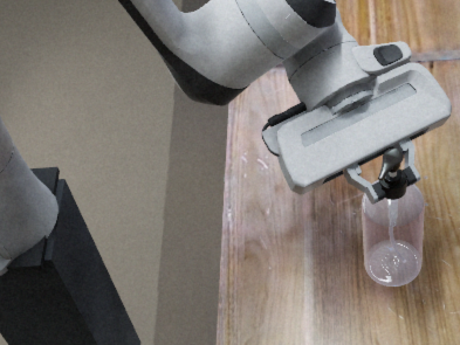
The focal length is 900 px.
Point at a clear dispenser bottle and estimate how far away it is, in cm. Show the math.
Pixel: (404, 215)
Edges: (363, 235), (423, 235)
Size in the image = 423 - 363 = 60 px
True size ~ 6.9 cm
Distance from the camera = focal length * true size / size in the image = 900 * 6.9 / 60 = 103.5 cm
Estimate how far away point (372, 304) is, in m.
1.11
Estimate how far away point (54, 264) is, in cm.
122.4
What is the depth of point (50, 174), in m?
1.29
